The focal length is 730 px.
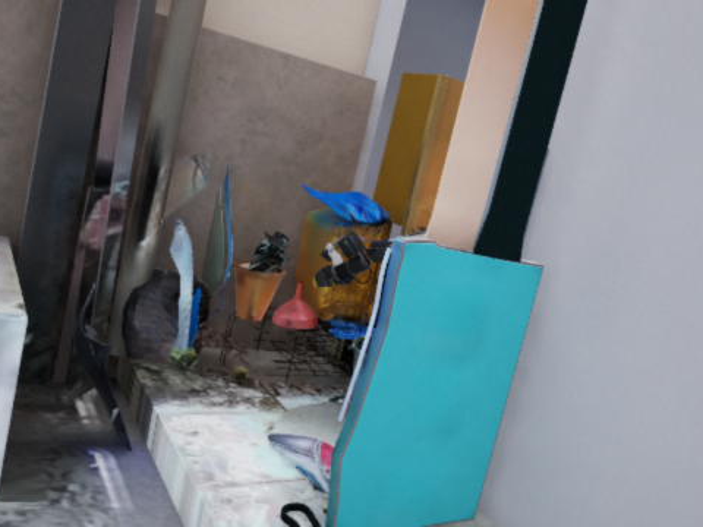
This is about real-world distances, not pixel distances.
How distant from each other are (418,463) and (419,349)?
28.5cm

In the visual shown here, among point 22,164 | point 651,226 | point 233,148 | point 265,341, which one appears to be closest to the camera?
point 651,226

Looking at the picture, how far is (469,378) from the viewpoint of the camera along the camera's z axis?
1.69 meters

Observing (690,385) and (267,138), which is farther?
(267,138)

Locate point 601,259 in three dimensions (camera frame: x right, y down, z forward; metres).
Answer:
(0.567, -0.008, 1.632)

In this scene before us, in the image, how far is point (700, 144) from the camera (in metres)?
1.45

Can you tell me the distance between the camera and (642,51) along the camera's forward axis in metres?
1.60

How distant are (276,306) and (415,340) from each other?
1282 millimetres

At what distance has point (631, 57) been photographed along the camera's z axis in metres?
1.63

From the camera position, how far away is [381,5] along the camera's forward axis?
270.3 cm

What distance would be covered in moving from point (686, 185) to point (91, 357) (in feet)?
4.82

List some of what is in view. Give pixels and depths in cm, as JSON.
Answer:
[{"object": "black strap", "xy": [302, 507], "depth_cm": 169.7}, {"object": "orange pot", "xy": [261, 287], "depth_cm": 246.1}, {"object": "teal door", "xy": [435, 356], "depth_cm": 162.1}, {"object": "red funnel", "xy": [295, 308], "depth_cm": 246.0}]

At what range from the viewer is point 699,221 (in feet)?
4.70

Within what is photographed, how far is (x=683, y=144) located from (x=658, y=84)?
0.526ft

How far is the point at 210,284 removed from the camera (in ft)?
8.21

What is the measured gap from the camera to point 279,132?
2.62 metres

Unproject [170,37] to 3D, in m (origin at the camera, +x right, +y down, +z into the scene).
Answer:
(-0.553, -0.693, 2.269)

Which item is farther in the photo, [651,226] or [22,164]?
[22,164]
